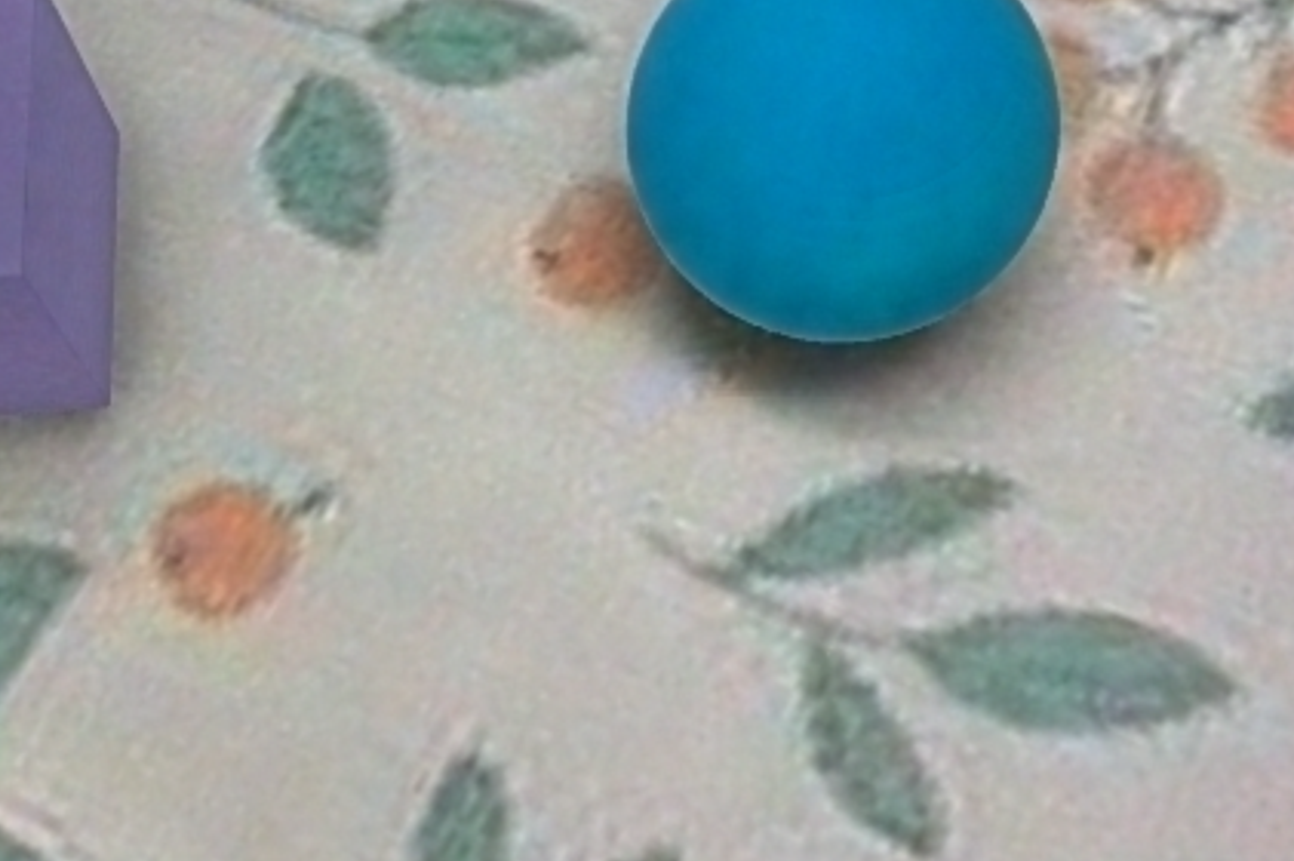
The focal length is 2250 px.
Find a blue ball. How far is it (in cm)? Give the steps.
Location: (791, 59)
Edges: (627, 126), (1059, 126)
Size in the image = 1059 − 627 = 432 px
True size ≈ 6.0 cm
Distance from the camera = focal length × true size / size in the image = 2250 × 6.0 / 432 = 31.2 cm
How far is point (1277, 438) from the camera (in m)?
0.336
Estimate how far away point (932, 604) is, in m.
0.332
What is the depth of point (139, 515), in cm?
35.1
